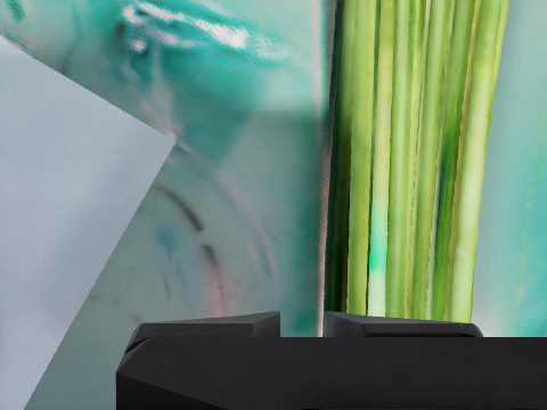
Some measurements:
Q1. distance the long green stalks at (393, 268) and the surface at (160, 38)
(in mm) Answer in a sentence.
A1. Going straight from the long green stalks at (393, 268) to the surface at (160, 38) covers 94 mm.

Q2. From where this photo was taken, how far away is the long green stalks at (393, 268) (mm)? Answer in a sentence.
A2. The z-distance from the camera to the long green stalks at (393, 268) is 240 mm.

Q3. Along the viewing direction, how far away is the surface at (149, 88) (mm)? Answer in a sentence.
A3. From the lens, the surface at (149, 88) is about 243 mm away.

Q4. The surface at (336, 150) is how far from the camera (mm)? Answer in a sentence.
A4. The range from the camera to the surface at (336, 150) is 238 mm.

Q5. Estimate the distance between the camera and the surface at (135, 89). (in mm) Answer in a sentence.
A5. The camera depth at the surface at (135, 89) is 243 mm.

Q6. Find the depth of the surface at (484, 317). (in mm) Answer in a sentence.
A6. The surface at (484, 317) has a depth from the camera of 258 mm.

